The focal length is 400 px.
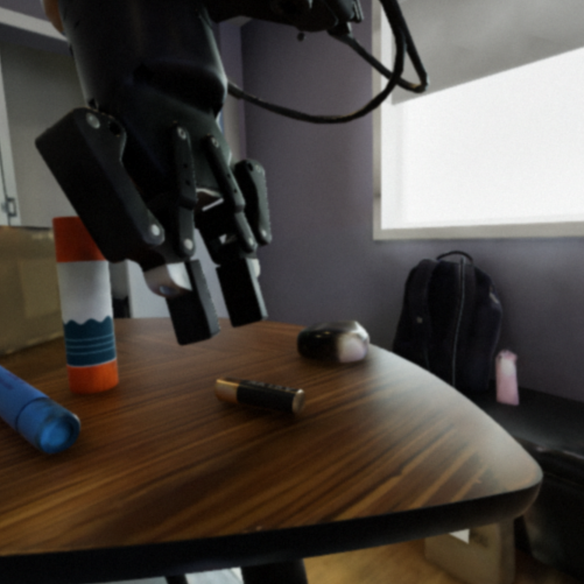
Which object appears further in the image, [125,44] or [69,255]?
[69,255]

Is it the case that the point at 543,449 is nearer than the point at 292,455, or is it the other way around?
the point at 292,455

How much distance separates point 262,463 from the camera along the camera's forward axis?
0.521 feet

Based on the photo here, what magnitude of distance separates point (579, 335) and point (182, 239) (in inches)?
66.37

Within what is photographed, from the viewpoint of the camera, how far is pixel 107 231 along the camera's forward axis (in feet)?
0.552

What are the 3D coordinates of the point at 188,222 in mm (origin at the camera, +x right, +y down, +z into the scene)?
(-49, -33, 190)

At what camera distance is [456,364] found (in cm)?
158.9

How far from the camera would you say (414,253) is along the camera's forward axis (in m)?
1.923

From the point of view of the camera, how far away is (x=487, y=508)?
13.6 centimetres

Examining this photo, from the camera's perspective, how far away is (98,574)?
0.391 ft

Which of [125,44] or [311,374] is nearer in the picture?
[125,44]

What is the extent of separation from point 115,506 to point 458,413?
15.4cm

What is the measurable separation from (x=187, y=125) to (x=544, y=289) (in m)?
1.657

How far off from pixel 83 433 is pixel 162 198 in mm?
117

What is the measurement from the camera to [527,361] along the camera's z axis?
5.262 feet

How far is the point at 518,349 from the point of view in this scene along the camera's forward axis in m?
1.624

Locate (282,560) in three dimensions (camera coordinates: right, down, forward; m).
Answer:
(-0.003, 0.085, 0.128)
